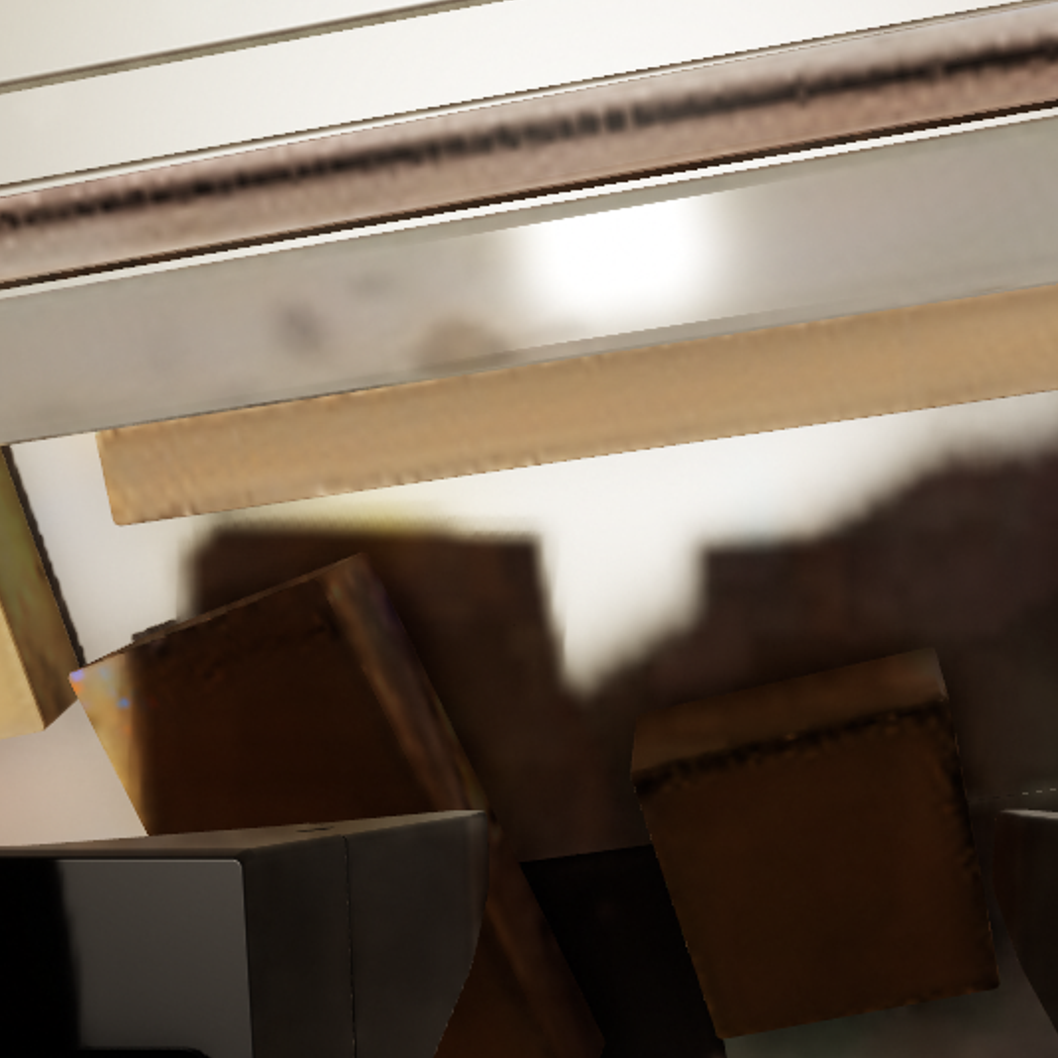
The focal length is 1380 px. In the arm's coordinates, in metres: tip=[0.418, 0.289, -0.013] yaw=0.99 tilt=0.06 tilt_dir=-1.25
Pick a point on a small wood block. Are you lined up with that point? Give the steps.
Small wood block: pixel (882, 894)
Where the gripper would land: (740, 762)
Gap right in the picture: about 0.020 m
Gap up in the picture: about -0.020 m
Picture right, in the arm's axes = (cos(yaw), sin(yaw)) = (cos(0.99), sin(0.99)) = (0.549, 0.836)
Picture up, in the arm's axes = (-sin(yaw), cos(yaw)) = (-0.836, 0.549)
Move = gap right * picture right + gap up * picture up = 0.020 * (0.549, 0.836) + (-0.020) * (-0.836, 0.549) = (0.028, 0.006) m
Target = tip + move = (0.418, 0.289) + (0.028, 0.006) = (0.446, 0.295) m
Distance to move = sqrt(0.028^2 + 0.006^2) = 0.029 m
Lined up (within 0.02 m)? 0.029 >= 0.02, so no
